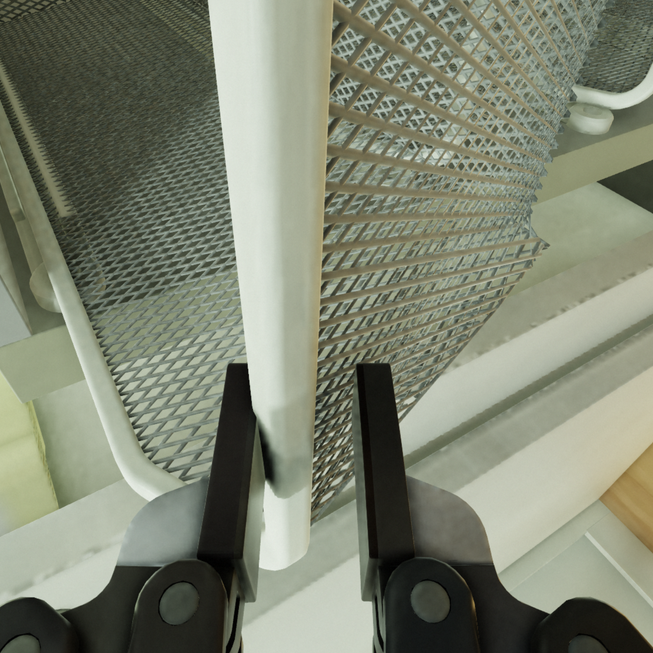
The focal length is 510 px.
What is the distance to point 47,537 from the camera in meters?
0.27

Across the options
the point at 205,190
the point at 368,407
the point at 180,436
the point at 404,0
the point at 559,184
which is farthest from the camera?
the point at 180,436

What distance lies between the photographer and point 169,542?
7.9 cm

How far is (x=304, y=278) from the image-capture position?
2.46 inches

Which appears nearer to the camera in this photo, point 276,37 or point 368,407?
point 276,37

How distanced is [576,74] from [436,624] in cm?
16.1

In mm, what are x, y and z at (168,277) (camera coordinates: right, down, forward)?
(-67, -21, 214)

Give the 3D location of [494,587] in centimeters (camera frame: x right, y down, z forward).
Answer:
(2.4, 3.8, 7.5)

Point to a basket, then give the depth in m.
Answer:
(281, 140), 0.048 m

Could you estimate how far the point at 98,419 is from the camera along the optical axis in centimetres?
48.6

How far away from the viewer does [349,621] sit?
0.51m

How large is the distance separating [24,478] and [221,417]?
1.262ft

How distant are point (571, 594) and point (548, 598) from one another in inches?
2.00

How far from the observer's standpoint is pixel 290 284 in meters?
0.06

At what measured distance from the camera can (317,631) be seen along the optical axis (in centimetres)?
46.2

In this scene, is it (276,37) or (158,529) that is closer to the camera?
(276,37)

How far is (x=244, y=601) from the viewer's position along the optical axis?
3.39 inches

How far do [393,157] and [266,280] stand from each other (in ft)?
0.11
